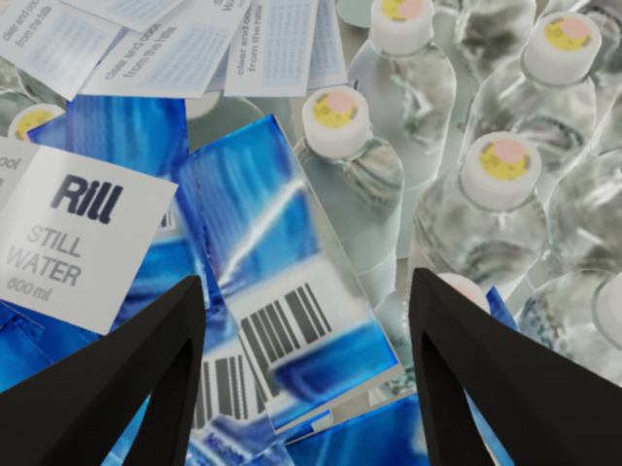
When the surface at [330, 461] and the surface at [244, 93] are compared by distance to the camera, the closer is the surface at [330, 461].
The surface at [448, 223] has a depth from the camera of 24 cm.
The distance from the camera to the surface at [545, 235] comes out to 24 cm.
In camera coordinates, the surface at [33, 192] has a depth of 18 cm.
The camera sees the surface at [252, 141] at a depth of 21 cm.
Measured from the camera, the surface at [593, 76] is 28 cm away.
